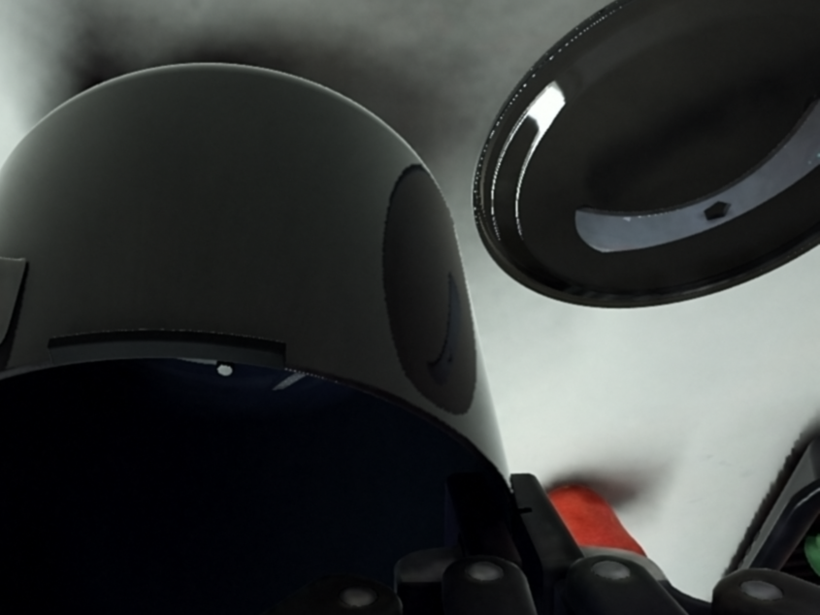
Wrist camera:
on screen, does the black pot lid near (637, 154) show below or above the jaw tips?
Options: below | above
above
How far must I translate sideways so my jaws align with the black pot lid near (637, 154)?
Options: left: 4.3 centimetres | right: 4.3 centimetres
right: 4.3 centimetres
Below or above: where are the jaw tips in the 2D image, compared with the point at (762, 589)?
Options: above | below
above
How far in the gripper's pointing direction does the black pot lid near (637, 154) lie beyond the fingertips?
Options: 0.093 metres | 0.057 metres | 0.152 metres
0.057 metres
